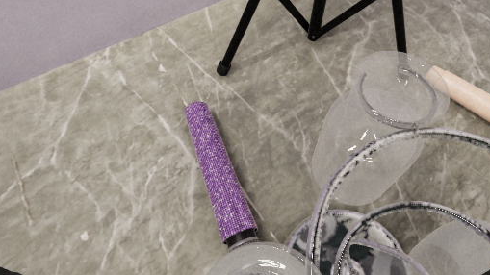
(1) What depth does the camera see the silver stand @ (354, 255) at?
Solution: 32.9 cm
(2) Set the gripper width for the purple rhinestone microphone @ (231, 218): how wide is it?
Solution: 3.7 cm
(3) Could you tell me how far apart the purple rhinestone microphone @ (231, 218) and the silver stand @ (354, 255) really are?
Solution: 13.8 cm
